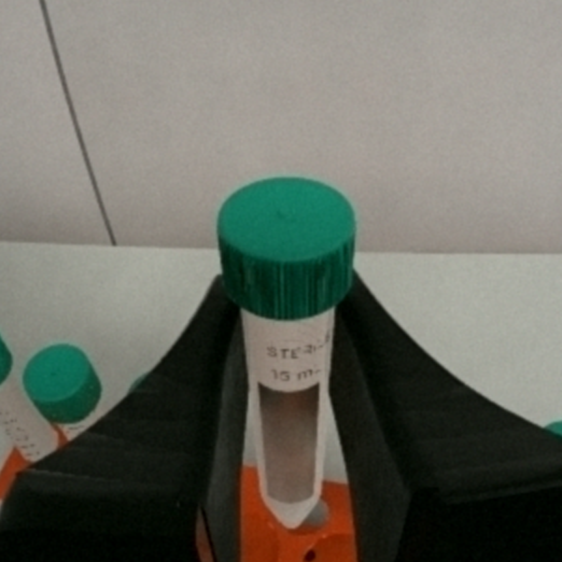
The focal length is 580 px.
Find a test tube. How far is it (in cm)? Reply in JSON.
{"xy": [295, 346], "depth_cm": 9.9}
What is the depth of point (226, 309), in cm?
9.9
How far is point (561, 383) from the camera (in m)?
0.274
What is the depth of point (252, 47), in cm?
31.6
